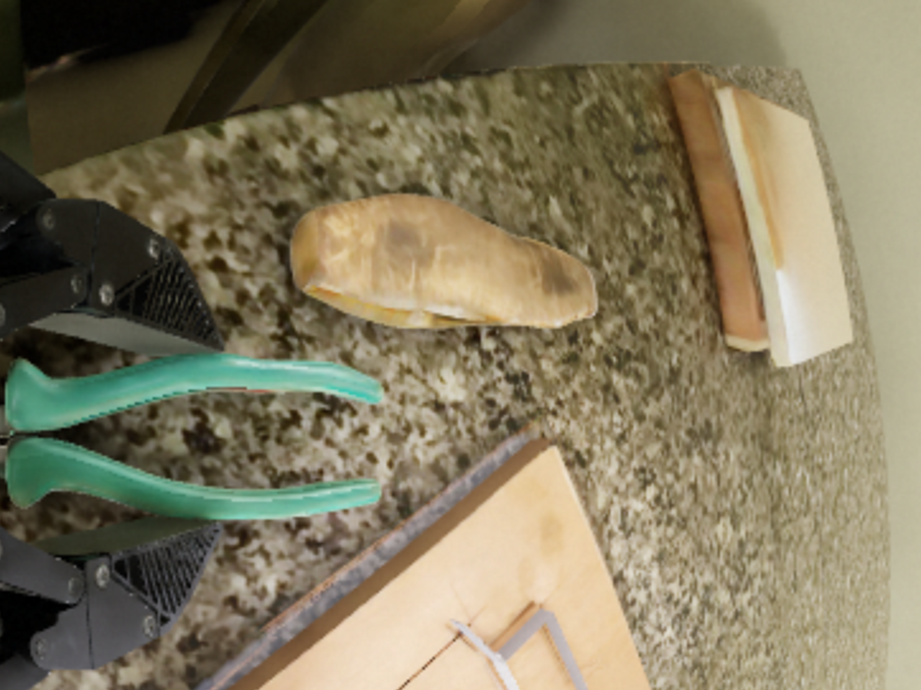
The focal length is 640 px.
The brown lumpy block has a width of 5.1 cm.
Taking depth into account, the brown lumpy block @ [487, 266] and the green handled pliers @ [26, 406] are 16.9 cm apart.
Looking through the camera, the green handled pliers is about 15.9 cm away.
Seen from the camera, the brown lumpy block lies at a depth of 23.8 cm.
